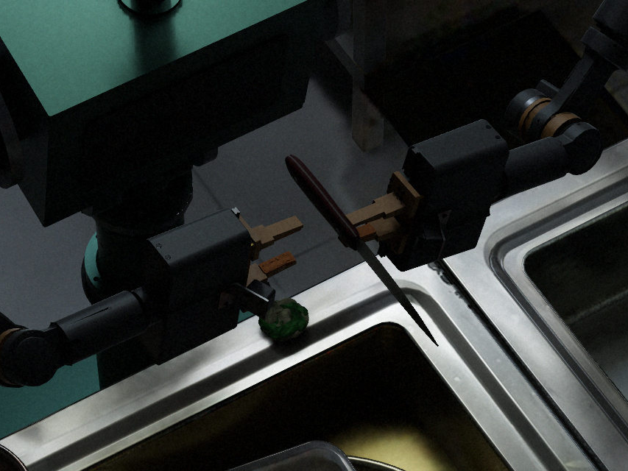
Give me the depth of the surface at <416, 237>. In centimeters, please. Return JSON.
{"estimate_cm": 286}
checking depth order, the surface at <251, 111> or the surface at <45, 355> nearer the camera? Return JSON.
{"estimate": "surface at <45, 355>"}
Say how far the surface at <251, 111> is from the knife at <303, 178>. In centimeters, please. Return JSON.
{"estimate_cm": 36}
